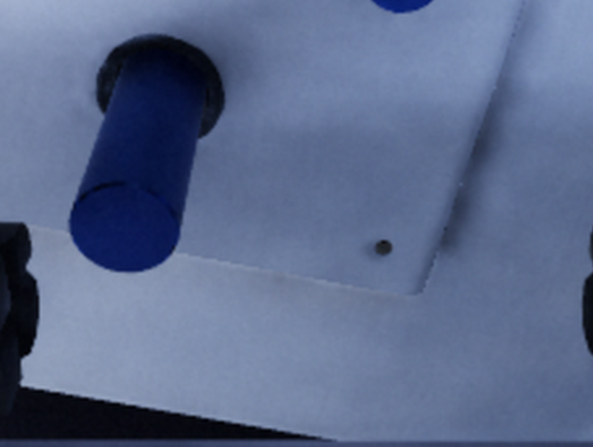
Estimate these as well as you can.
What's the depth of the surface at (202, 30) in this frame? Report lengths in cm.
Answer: 18.5 cm
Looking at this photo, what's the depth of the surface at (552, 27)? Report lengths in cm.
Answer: 19.3 cm
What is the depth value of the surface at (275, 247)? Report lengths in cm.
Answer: 21.0 cm
